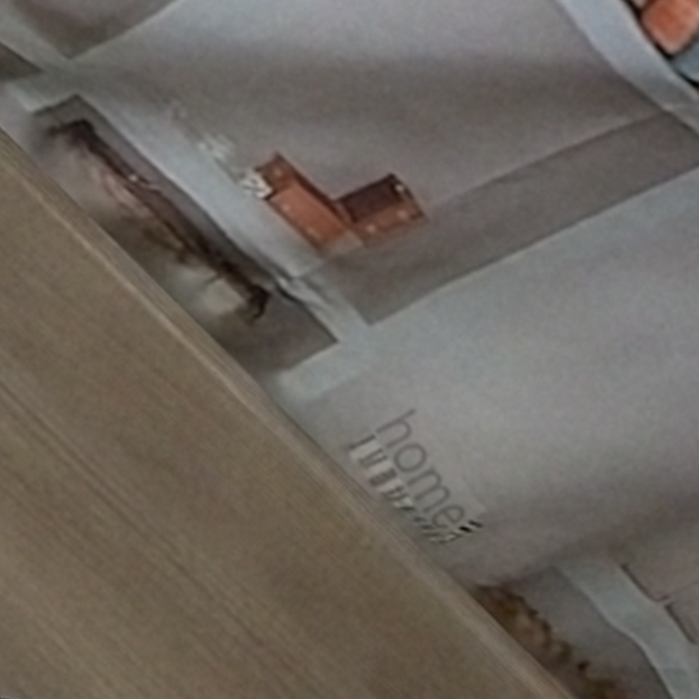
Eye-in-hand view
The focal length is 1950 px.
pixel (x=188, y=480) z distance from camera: 0.824 m.
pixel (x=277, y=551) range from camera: 0.852 m.
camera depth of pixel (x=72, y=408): 0.785 m.
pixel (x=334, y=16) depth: 0.769 m.
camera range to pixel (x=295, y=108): 0.814 m.
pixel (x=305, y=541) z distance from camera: 0.870 m.
